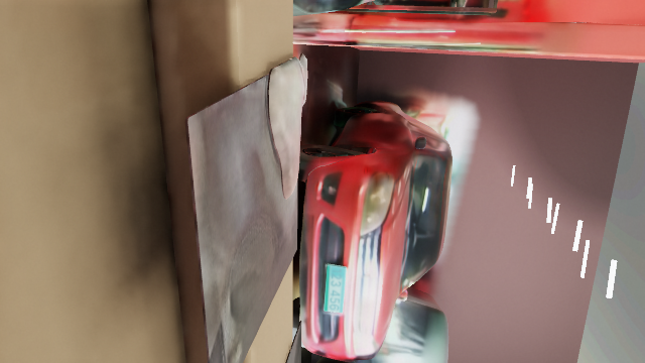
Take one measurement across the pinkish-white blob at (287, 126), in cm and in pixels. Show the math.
Actual span: about 6.5 cm
Edge pixels: (287, 60), (287, 199)
Span in the image = 199 - 60 = 139 px
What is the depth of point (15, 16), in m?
0.103
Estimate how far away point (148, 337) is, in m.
0.173
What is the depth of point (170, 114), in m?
0.163
